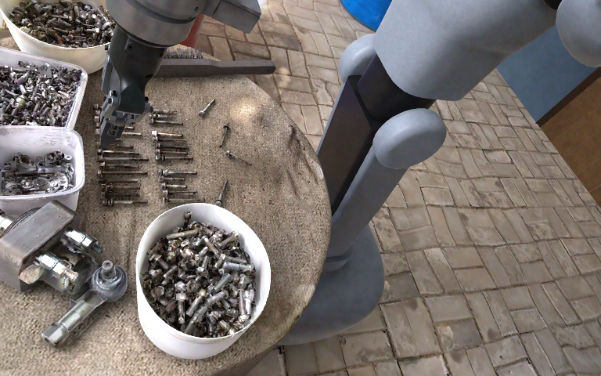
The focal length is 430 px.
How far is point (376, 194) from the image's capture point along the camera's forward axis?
3.359ft

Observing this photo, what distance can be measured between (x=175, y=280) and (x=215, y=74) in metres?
0.414

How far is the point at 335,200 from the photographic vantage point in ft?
3.479

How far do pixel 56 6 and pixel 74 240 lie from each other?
411 mm

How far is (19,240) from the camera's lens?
422 mm

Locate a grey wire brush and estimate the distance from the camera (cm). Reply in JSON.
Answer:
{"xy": [178, 66], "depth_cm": 70.7}

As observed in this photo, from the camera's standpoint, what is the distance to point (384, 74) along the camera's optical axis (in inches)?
31.71

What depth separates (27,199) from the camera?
1.492ft

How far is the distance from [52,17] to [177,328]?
0.496 m

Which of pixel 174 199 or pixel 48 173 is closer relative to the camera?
pixel 48 173

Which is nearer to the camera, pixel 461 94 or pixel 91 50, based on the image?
pixel 91 50

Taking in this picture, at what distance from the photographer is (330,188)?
3.522ft

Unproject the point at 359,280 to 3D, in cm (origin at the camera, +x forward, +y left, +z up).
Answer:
(138.7, -19.1, -30.0)

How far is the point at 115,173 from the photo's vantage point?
58.3 centimetres

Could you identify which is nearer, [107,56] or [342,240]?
[107,56]

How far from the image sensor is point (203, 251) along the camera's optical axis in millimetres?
484

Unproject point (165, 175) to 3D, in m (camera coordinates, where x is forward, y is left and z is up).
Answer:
(0.613, 0.193, 0.018)

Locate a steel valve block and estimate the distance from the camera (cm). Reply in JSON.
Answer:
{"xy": [25, 262], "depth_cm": 42.2}

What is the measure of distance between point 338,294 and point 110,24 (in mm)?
976
